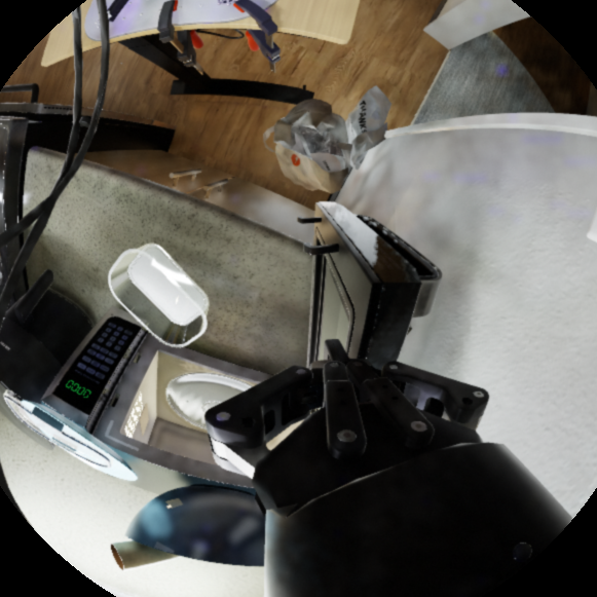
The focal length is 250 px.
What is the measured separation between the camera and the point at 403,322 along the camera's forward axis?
0.14 meters

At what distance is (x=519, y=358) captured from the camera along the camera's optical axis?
185mm

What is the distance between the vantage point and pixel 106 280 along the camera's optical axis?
404 millimetres

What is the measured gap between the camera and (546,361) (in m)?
0.15

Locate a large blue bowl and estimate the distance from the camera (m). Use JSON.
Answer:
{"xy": [183, 533], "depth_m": 0.171}

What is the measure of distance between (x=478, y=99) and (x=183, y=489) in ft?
6.50

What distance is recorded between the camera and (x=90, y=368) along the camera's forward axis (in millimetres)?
283

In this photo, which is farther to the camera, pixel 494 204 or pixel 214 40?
pixel 214 40

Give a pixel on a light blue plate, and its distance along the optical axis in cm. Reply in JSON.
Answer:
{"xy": [117, 472], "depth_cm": 27.8}

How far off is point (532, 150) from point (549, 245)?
163 mm

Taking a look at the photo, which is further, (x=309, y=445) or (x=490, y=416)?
(x=490, y=416)

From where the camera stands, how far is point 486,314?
246 mm

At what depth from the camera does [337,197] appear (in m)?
1.06

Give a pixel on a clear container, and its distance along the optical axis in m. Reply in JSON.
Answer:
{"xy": [148, 284], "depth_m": 0.412}

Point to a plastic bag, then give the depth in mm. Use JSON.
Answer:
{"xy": [361, 124], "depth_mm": 726}

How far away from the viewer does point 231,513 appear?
22.6 cm

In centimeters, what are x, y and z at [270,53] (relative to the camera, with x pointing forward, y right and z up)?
(29.1, -5.2, 44.7)

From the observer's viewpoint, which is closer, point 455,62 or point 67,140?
point 67,140

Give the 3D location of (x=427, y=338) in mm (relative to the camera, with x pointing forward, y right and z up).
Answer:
(333, 194, -62)

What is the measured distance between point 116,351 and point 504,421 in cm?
55.1

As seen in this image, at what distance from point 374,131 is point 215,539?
3.555ft
